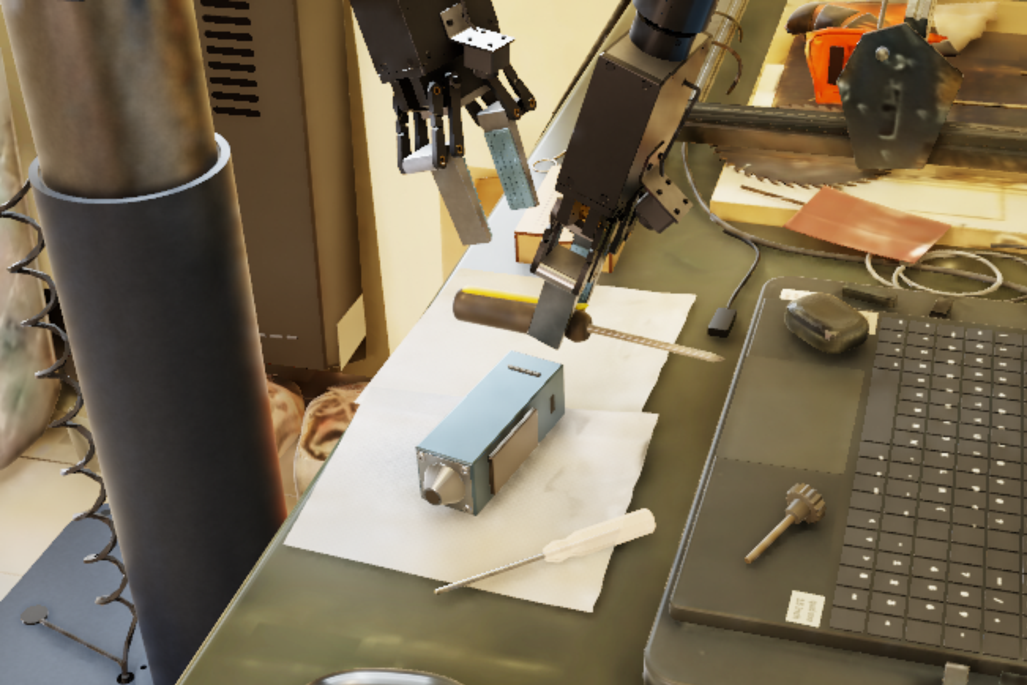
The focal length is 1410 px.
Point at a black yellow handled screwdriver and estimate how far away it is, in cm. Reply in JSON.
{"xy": [470, 305], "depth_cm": 96.0}
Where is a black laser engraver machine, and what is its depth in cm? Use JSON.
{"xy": [887, 71], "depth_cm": 121.7}
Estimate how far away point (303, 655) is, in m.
0.797
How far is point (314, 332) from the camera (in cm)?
217.9
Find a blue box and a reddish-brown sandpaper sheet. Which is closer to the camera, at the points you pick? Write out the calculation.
Blue box: pixel (466, 455), depth ≈ 87.8 cm
Reddish-brown sandpaper sheet: pixel (912, 234), depth ≈ 118.7 cm
Compare the depths: 87.8 < 118.7
Closer to the camera: blue box
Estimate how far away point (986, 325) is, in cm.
103.2
